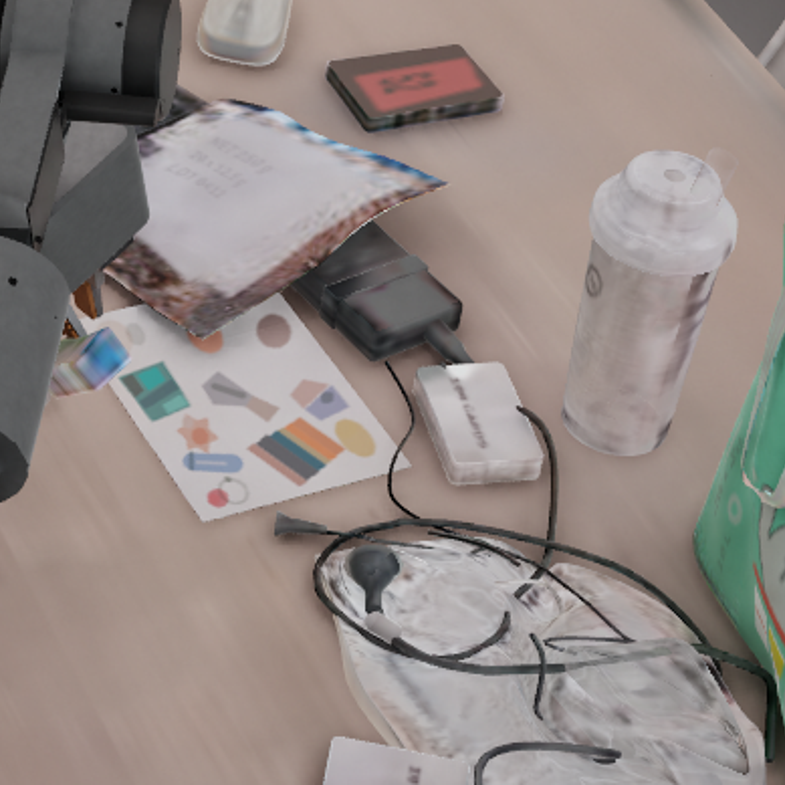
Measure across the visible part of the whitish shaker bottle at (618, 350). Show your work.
Actual size ~ 7.6 cm
Edges: (573, 339), (687, 367)
Size in the image = sqrt((687 - 573)**2 + (367 - 339)**2) = 117 px
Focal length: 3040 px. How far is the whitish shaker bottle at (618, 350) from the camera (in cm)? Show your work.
Depth = focal length * actual size / size in the image = 3040 * 7.6 / 117 = 197.5 cm
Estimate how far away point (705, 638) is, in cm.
187.8
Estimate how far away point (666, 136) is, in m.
2.321
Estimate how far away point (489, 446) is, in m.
1.990
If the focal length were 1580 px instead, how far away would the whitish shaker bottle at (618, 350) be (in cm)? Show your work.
Depth = focal length * actual size / size in the image = 1580 * 7.6 / 117 = 102.6 cm
